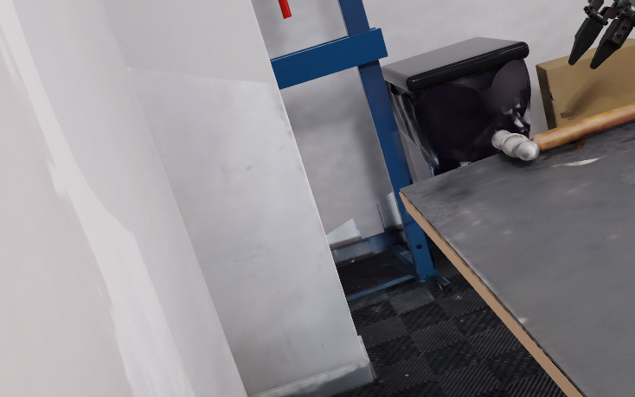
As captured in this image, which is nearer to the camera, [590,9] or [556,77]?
[590,9]

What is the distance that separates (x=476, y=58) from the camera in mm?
2382

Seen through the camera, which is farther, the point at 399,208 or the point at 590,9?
the point at 399,208

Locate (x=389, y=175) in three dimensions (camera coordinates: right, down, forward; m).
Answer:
(0.264, -0.085, 2.549)

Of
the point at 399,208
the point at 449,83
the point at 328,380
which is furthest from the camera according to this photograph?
the point at 399,208

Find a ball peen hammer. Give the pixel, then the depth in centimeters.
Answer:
[507, 138], 82.4 centimeters

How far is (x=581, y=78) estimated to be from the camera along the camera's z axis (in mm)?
2599

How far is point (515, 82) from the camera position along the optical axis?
7.992 ft

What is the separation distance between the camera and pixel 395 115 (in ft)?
9.221

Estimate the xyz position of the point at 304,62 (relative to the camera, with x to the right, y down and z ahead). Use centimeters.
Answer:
(-4.1, -46.2, 238.5)

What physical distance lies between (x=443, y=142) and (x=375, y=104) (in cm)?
27.5

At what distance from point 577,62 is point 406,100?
2.169ft

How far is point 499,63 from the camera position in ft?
7.848

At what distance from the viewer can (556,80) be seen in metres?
2.590

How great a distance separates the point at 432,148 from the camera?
250.2cm

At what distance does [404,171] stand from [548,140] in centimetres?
174.5

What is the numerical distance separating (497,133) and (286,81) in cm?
159.2

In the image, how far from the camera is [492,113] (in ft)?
8.063
